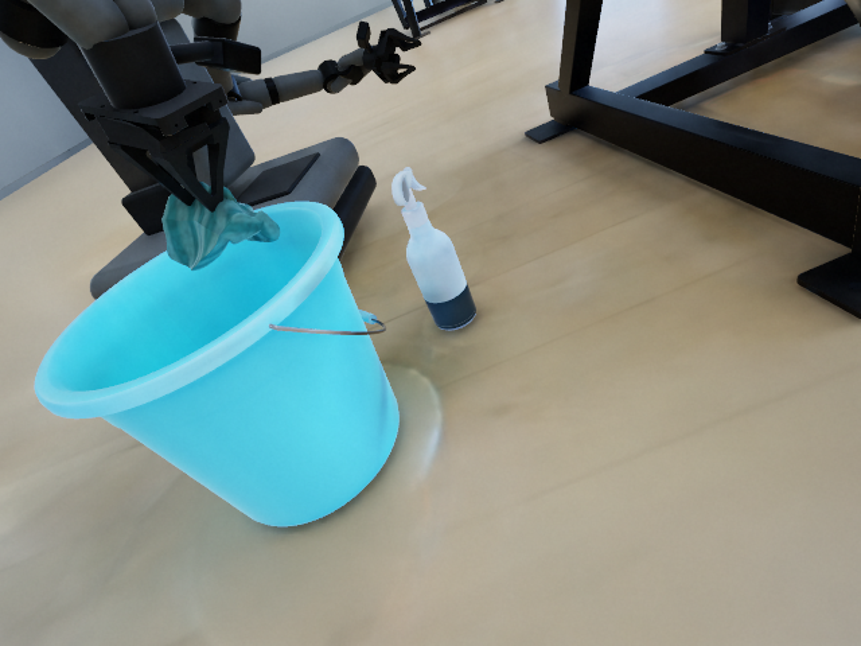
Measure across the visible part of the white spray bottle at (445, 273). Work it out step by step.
True size: about 6.6 cm
Edges: (418, 284), (461, 267)
Size in pixels = sqrt((461 - 418)^2 + (284 - 267)^2) = 46 px
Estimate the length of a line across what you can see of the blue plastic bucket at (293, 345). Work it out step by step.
True size: about 36.4 cm
Edges: (163, 253), (287, 526)
Size in pixels = sqrt((287 - 163)^2 + (526 - 253)^2) = 300 px
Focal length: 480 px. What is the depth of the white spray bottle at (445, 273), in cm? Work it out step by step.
Depth = focal length * true size / size in pixels = 480 * 6.6 / 46 = 68.9 cm
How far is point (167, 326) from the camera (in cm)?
60.3
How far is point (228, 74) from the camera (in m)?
1.093
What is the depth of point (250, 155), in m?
1.004
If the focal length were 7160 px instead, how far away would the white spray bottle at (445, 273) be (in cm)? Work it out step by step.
Depth = focal length * true size / size in pixels = 7160 * 6.6 / 46 = 1027.3 cm
